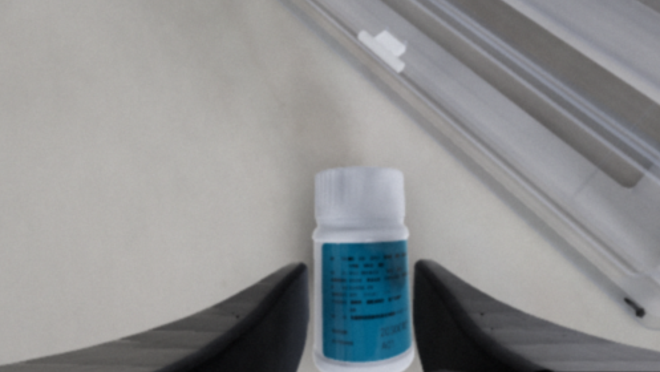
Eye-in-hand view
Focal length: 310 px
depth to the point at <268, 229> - 0.161 meters
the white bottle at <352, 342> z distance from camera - 0.101 meters
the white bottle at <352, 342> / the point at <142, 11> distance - 0.251 meters
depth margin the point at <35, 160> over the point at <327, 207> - 0.082 meters
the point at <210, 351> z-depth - 0.043 meters
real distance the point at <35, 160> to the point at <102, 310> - 0.098 meters
